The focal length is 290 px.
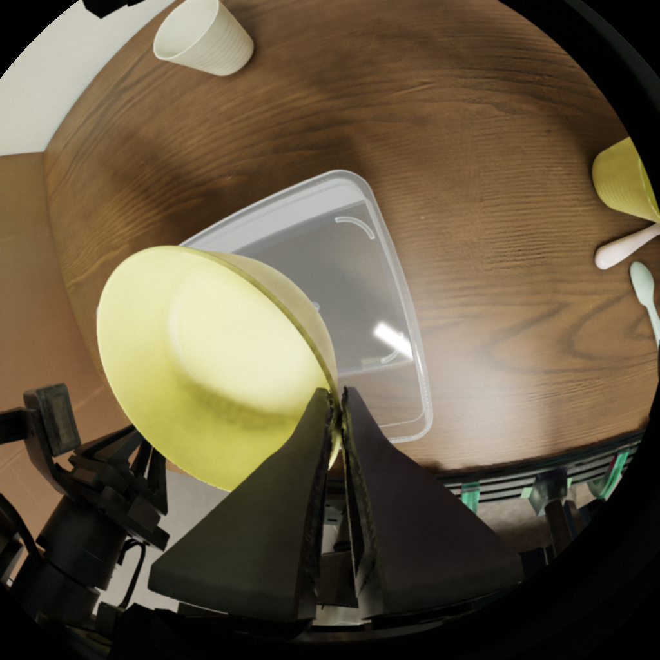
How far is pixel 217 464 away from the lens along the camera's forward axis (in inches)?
5.28

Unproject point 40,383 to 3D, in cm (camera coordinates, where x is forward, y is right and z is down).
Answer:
(34.3, -56.2, 10.4)

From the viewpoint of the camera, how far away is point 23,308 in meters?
0.321

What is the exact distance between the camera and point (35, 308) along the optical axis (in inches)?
13.68

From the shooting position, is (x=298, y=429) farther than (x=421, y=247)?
No

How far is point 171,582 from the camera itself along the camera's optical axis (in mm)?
23

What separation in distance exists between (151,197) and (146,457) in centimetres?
29.9

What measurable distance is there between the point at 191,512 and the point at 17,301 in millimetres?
713

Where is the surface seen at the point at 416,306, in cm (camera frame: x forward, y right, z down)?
(25.4, 8.0, -2.2)

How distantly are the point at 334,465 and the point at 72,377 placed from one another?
0.550 m

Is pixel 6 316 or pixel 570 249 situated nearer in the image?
pixel 570 249

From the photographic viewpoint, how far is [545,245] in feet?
0.648

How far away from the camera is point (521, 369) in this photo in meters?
0.245

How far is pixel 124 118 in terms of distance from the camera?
0.822 feet

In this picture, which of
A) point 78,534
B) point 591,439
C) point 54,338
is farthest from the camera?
point 54,338

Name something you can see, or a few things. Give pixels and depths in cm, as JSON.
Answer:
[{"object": "off-white cup", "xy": [213, 39], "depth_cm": 13.5}, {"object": "mint green spoon", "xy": [641, 274], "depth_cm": 15.9}]

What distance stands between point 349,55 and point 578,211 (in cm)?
25.4

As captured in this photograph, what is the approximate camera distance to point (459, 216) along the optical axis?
0.700ft
